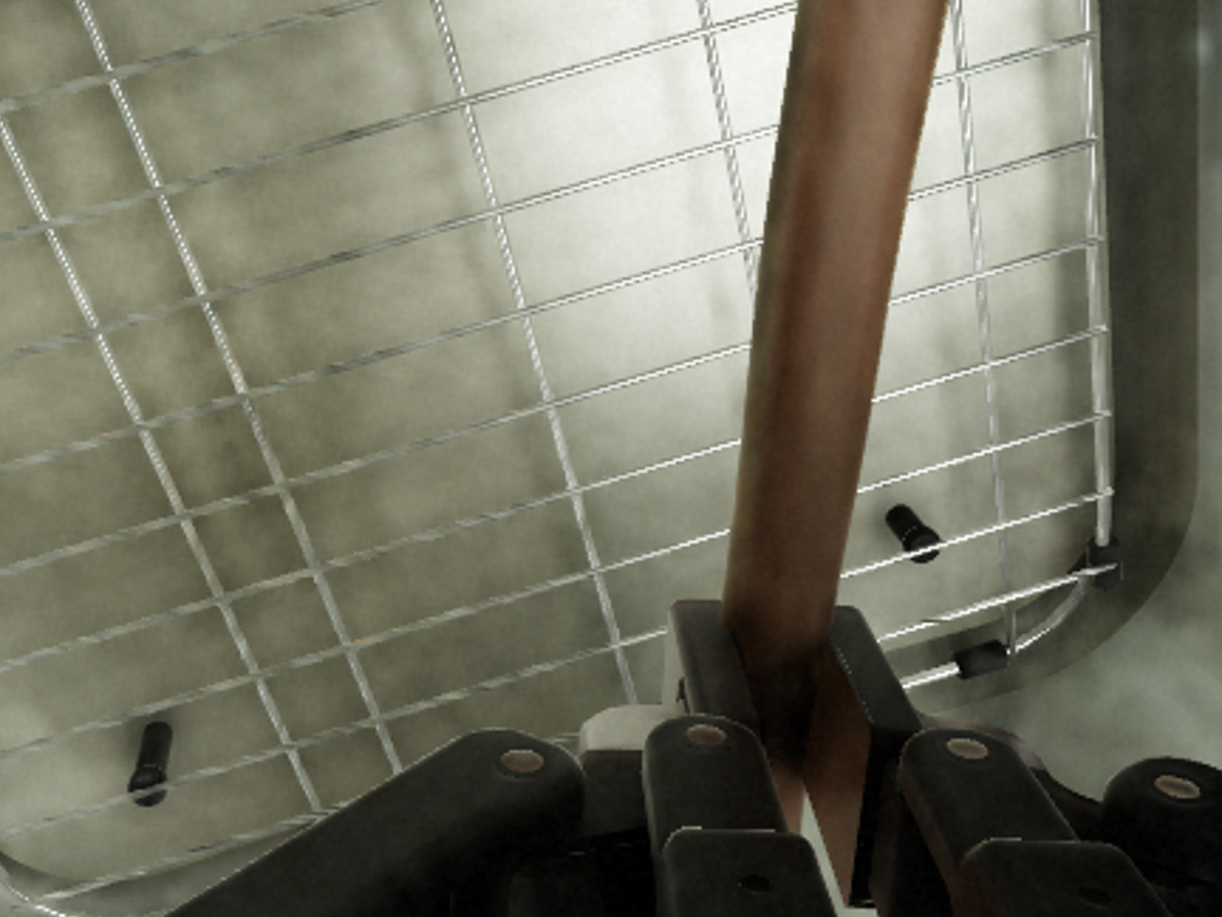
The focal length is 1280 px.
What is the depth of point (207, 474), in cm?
36.2
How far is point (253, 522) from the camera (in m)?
0.37
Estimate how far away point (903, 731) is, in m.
0.13
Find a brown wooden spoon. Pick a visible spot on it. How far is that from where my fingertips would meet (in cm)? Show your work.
Where the fingertips would meet: at (757, 668), depth ≈ 17.1 cm
Brown wooden spoon: at (872, 52), depth ≈ 12.7 cm
Forward = object depth - fingertip depth = 12.7 - 17.1 = -4.4 cm
Right of the fingertips ≈ 0.5 cm
Down from the fingertips ≈ -6.7 cm
Straight-line distance = √(forward² + right² + down²) = √((-4.4)² + 0.5² + (-6.7)²) = 8.0 cm
